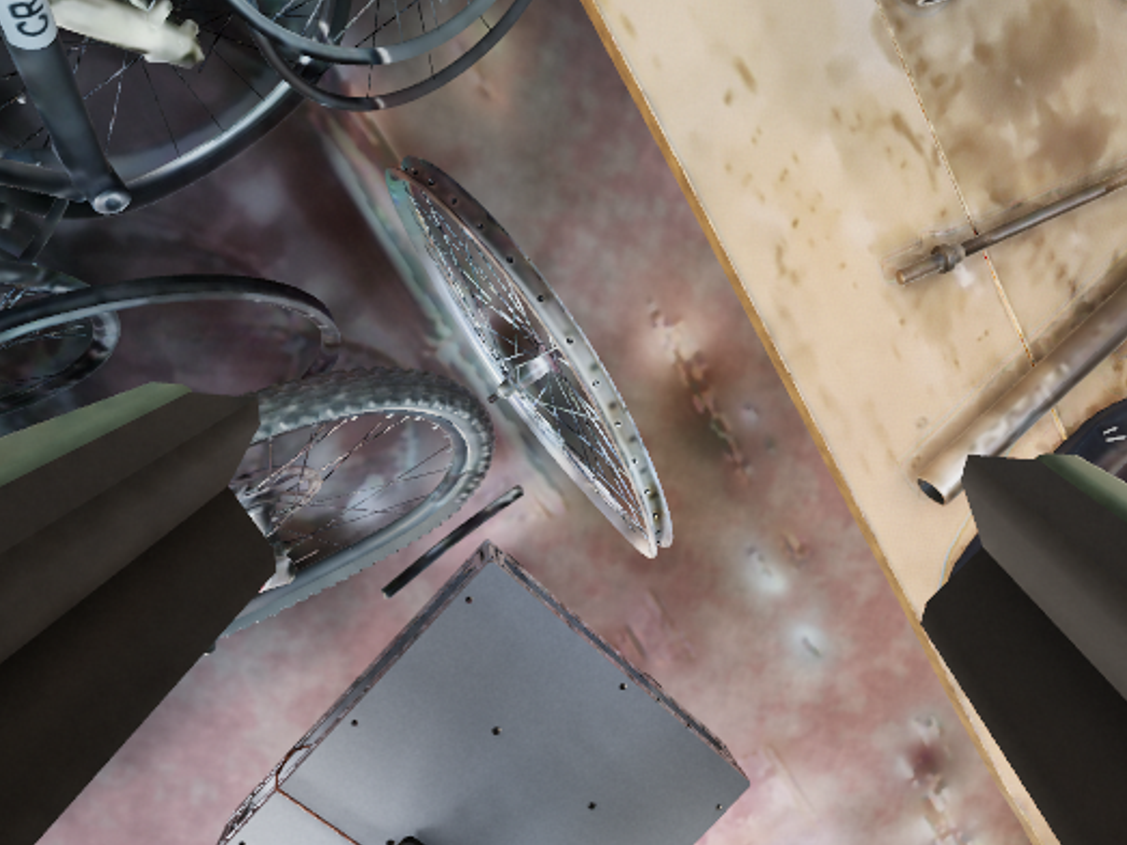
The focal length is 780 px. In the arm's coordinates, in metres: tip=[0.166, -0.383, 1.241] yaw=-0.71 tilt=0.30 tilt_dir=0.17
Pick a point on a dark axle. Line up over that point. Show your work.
Dark axle: pixel (947, 261)
Spot straight below the gripper: (469, 366)
Offset right in the picture ≈ 0.257 m
Offset up in the picture ≈ 0.089 m
Picture right, in the arm's axes = (cos(yaw), sin(yaw)) = (cos(-0.71), sin(-0.71)) = (0.758, -0.652)
Picture up, in the arm's axes = (-sin(yaw), cos(yaw)) = (0.652, 0.758)
Move = offset right * picture right + offset up * picture up = 0.257 * (0.758, -0.652) + 0.089 * (0.652, 0.758) = (0.253, -0.100) m
Target = tip + move = (0.166, -0.383) + (0.253, -0.100) = (0.419, -0.483) m
Distance to move = sqrt(0.253^2 + (-0.100)^2) = 0.272 m
Lined up before the move (within 0.02 m)? 0.272 >= 0.02, so no
